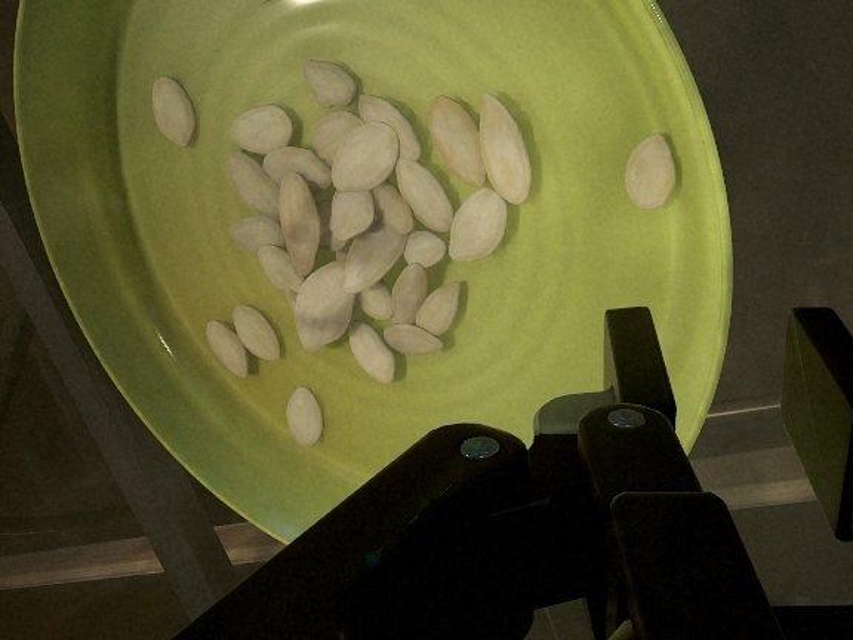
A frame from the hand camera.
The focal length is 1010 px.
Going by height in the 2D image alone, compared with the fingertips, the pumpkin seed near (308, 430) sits lower.
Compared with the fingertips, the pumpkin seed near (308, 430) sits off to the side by 93 millimetres left.
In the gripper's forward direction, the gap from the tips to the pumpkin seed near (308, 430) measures 84 millimetres.
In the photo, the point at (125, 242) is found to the left of the gripper.
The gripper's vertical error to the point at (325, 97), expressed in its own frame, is 29 millimetres up.
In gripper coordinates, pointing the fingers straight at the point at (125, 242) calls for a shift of 143 millimetres left and 16 millimetres down.
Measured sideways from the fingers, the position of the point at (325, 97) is 78 millimetres left.
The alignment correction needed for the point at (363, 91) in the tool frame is 69 millimetres left and 31 millimetres up.
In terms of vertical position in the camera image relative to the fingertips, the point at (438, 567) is further down.
